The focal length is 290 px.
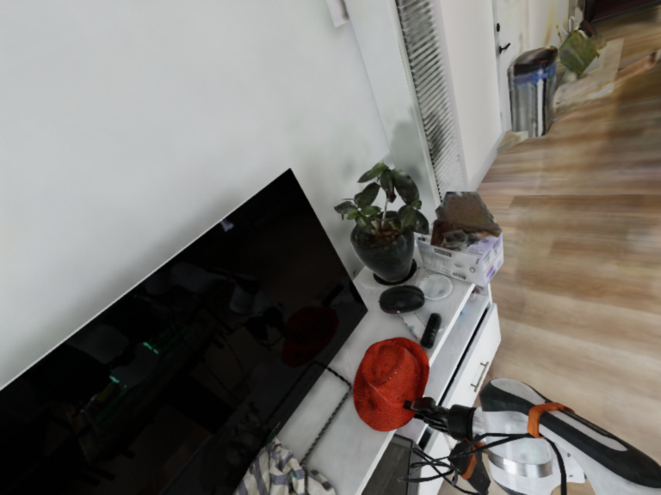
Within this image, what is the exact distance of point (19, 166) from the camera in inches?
22.71

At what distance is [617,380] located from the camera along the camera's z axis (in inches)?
43.82

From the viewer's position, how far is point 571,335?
129.6 cm

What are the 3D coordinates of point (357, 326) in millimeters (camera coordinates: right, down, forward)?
(99, 288, 1047)

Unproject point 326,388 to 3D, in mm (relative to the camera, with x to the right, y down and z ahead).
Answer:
(-12, 448, 906)

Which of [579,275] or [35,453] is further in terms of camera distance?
[579,275]

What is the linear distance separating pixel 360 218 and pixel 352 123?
0.520 metres

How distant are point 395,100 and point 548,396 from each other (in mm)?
1401

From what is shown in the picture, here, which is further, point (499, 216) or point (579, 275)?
point (499, 216)

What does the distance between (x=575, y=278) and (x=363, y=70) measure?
148.9 centimetres

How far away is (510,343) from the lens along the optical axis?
137.4cm

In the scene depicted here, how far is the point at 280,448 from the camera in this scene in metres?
0.755

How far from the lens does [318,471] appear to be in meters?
0.739

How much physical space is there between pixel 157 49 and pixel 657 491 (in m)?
1.166

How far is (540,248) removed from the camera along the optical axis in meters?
1.716

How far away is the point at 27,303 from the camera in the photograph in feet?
1.998

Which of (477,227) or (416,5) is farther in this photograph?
(416,5)
